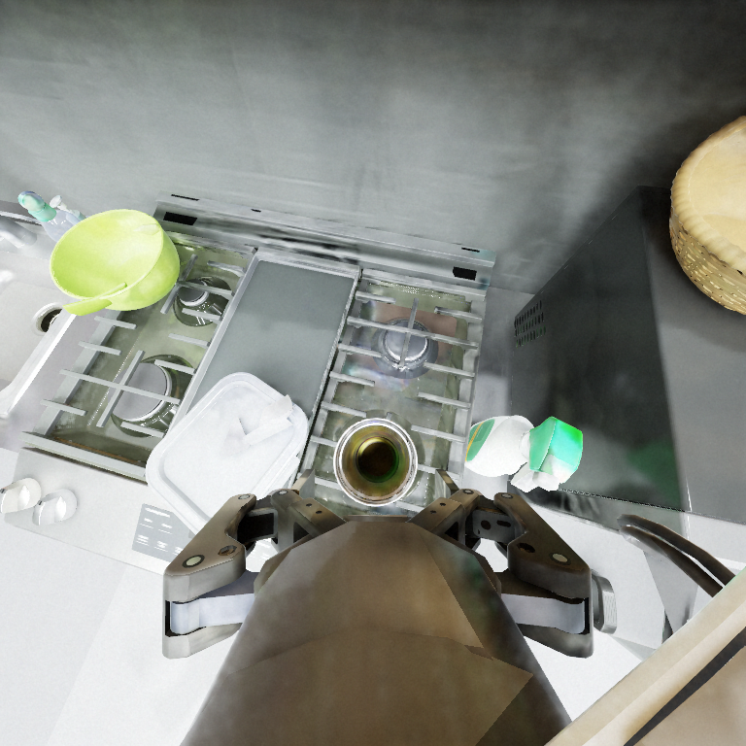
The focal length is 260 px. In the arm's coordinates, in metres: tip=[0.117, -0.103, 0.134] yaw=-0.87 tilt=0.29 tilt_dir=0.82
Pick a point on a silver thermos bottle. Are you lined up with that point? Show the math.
Silver thermos bottle: at (377, 474)
Where the gripper would land: (378, 466)
Gap right in the picture ≈ -0.003 m
Gap up in the picture ≈ -0.011 m
Picture right, in the arm's axes = (cos(yaw), sin(yaw)) = (cos(-0.87), sin(-0.87)) = (0.645, -0.764)
Picture up, in the arm's axes = (-sin(yaw), cos(yaw)) = (0.764, 0.645)
Move = gap right × picture right + gap up × picture up = -0.003 × (0.645, -0.764) + (-0.011) × (0.764, 0.645) = (-0.010, -0.005) m
Goal = tip + move = (0.117, -0.103) + (-0.010, -0.005) = (0.107, -0.108) m
Distance to move = √((-0.010)² + (-0.005)²) = 0.011 m
Lined up (within 0.02 m)? 0.011 < 0.02, so yes
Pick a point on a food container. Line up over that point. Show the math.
Food container: at (236, 444)
Where the gripper would land: (378, 466)
Gap right in the picture ≈ -0.201 m
Gap up in the picture ≈ 0.033 m
Picture right, in the arm's axes = (cos(yaw), sin(yaw)) = (cos(-0.87), sin(-0.87)) = (0.645, -0.764)
Picture up, in the arm's axes = (-sin(yaw), cos(yaw)) = (0.764, 0.645)
Move = gap right × picture right + gap up × picture up = -0.201 × (0.645, -0.764) + 0.033 × (0.764, 0.645) = (-0.104, 0.175) m
Goal = tip + move = (0.117, -0.103) + (-0.104, 0.175) = (0.013, 0.072) m
Distance to move = √((-0.104)² + 0.175²) = 0.204 m
Already lined up (within 0.02 m)? 0.204 ≥ 0.02, so no
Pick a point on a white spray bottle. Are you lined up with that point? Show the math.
White spray bottle: at (483, 453)
Where the gripper would land: (378, 466)
Gap right in the picture ≈ 0.154 m
Gap up in the picture ≈ 0.019 m
Picture right, in the arm's axes = (cos(yaw), sin(yaw)) = (cos(-0.87), sin(-0.87)) = (0.645, -0.764)
Picture up, in the arm's axes = (-sin(yaw), cos(yaw)) = (0.764, 0.645)
Move = gap right × picture right + gap up × picture up = 0.154 × (0.645, -0.764) + 0.019 × (0.764, 0.645) = (0.114, -0.105) m
Goal = tip + move = (0.117, -0.103) + (0.114, -0.105) = (0.231, -0.208) m
Distance to move = √(0.114² + (-0.105)²) = 0.155 m
Lined up (within 0.02 m)? 0.155 ≥ 0.02, so no
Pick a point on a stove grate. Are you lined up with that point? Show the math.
Stove grate: at (461, 412)
Where the gripper would land: (378, 466)
Gap right in the picture ≈ 0.145 m
Gap up in the picture ≈ 0.088 m
Picture right, in the arm's axes = (cos(yaw), sin(yaw)) = (cos(-0.87), sin(-0.87)) = (0.645, -0.764)
Picture up, in the arm's axes = (-sin(yaw), cos(yaw)) = (0.764, 0.645)
Move = gap right × picture right + gap up × picture up = 0.145 × (0.645, -0.764) + 0.088 × (0.764, 0.645) = (0.161, -0.054) m
Goal = tip + move = (0.117, -0.103) + (0.161, -0.054) = (0.278, -0.157) m
Distance to move = √(0.161² + (-0.054)²) = 0.170 m
Lined up (within 0.02 m)? 0.170 ≥ 0.02, so no
